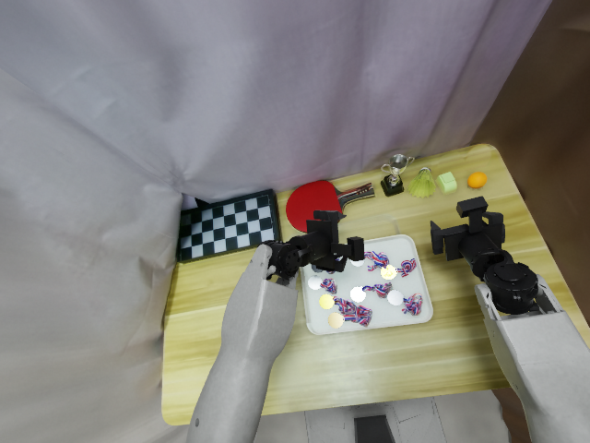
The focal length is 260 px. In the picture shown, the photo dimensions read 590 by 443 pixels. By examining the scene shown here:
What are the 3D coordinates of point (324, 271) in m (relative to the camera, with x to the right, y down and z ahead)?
(0.081, 0.141, 0.740)

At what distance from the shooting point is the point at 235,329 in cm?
42.4

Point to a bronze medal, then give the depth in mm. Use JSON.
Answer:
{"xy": [336, 318], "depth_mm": 688}

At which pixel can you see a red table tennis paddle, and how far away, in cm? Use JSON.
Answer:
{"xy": [318, 196], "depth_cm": 81.2}

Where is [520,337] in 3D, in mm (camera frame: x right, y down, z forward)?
(326, 167, 382)

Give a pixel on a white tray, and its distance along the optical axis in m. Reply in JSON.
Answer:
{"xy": [316, 314], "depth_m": 0.706}

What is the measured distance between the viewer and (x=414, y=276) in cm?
69.1

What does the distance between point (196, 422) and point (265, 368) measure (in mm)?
121

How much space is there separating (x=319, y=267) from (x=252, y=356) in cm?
25.6

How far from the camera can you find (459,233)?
52.8 cm

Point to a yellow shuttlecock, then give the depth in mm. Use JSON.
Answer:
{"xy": [424, 177], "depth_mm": 713}

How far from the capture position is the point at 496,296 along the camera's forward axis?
42.5 centimetres

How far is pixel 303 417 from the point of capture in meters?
1.263

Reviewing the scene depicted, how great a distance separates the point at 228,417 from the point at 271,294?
0.180 m

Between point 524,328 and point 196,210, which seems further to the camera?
point 196,210

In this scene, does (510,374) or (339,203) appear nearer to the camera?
(510,374)

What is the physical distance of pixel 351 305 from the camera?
0.689 meters

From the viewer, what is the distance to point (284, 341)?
1.468 ft

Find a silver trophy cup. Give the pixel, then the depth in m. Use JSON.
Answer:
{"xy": [395, 183], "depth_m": 0.747}

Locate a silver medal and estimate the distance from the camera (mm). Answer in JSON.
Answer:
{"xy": [416, 306], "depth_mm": 641}

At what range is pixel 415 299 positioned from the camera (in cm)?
66.0

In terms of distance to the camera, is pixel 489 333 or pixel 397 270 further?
pixel 397 270

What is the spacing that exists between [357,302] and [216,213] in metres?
0.494
